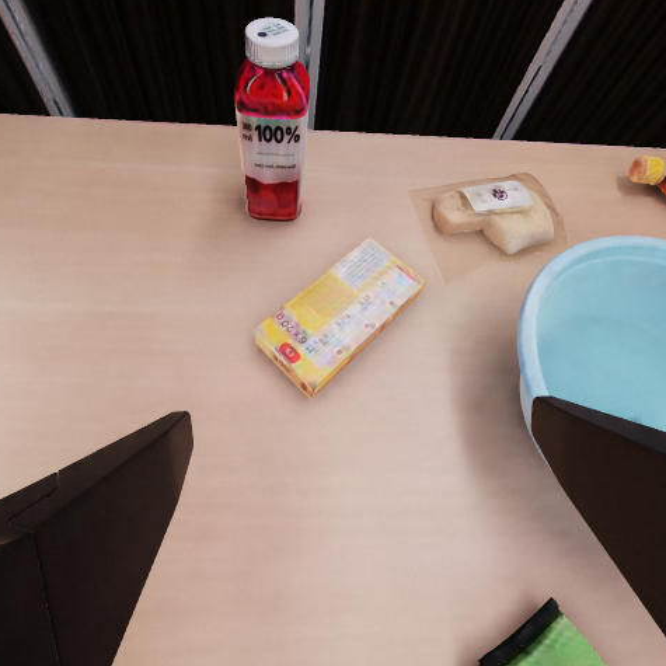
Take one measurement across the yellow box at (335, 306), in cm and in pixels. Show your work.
Actual span ≈ 7.4 cm
Edges: (312, 282), (370, 342)
Apparent span = √((370 - 312)² + (342 - 282)²) = 83 px
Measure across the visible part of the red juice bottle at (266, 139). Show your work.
Actual span ≈ 5.9 cm
Edges: (238, 139), (306, 141)
Apparent span = √((306 - 238)² + (141 - 139)²) = 68 px
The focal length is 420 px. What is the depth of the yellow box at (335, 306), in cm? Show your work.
Distance = focal length · actual span / apparent span = 420 · 7.4 / 83 = 37.4 cm
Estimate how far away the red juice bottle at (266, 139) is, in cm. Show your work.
Distance = focal length · actual span / apparent span = 420 · 5.9 / 68 = 36.4 cm
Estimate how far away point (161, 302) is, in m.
0.391
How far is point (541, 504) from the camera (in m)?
0.325
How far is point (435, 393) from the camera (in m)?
0.365
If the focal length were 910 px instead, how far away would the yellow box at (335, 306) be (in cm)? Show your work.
Distance = focal length · actual span / apparent span = 910 · 7.4 / 83 = 81.1 cm
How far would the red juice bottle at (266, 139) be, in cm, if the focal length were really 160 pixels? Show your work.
Distance = focal length · actual span / apparent span = 160 · 5.9 / 68 = 13.9 cm
